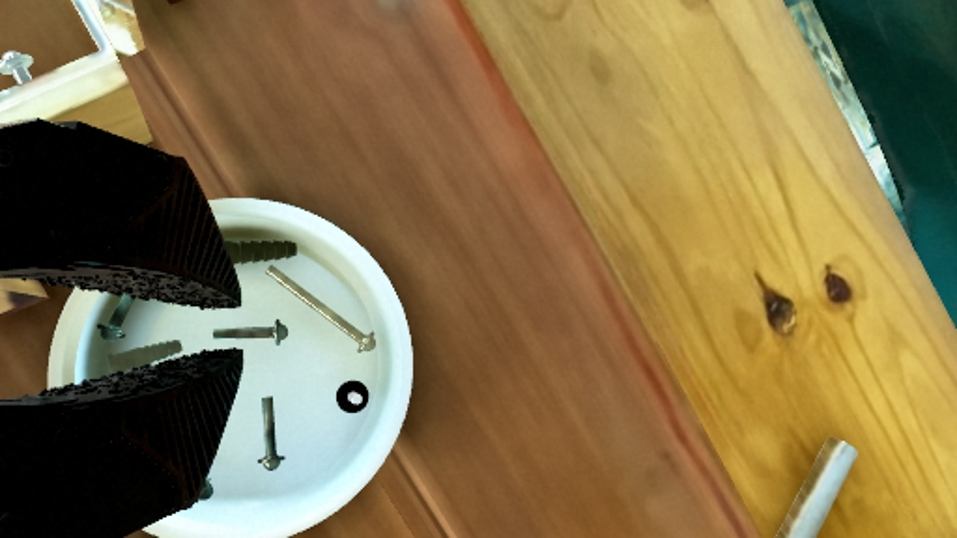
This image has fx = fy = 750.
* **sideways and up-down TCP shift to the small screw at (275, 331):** 0.2cm right / 0.1cm down
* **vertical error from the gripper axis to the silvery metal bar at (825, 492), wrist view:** 11.3cm down
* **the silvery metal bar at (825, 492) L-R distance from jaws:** 25.9cm right
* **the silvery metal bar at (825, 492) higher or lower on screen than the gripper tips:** lower
